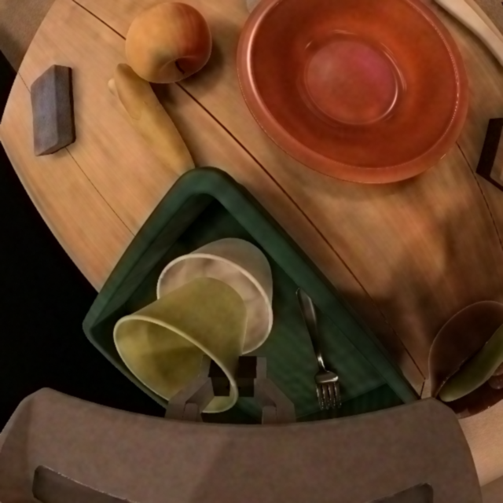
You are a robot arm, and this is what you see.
(1) Check whether the end effector's approach axis comes within 4 cm of the metal fork.
Solution: Nope.
(2) What lateral offset separates the banana from the gripper's fingertips? A rough figure will do.
Solution: Left by 8 cm.
(3) Are your fingers closer to the orange bowl located at (354, 101) or the blue-grey sponge?
Solution: The orange bowl.
